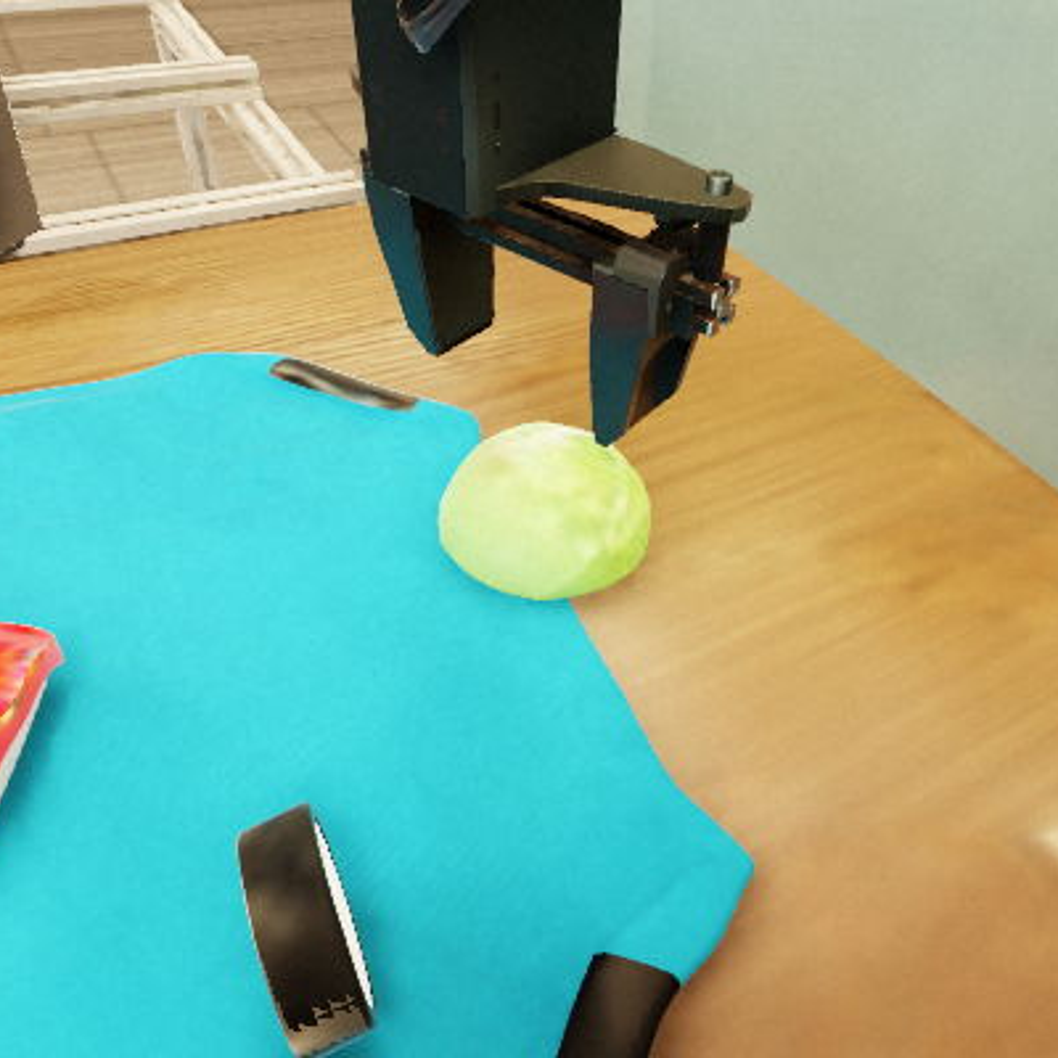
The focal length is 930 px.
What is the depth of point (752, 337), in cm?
37.8
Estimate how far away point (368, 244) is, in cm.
40.5
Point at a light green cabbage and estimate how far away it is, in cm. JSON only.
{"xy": [525, 522], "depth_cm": 25.4}
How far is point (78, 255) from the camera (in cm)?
37.7
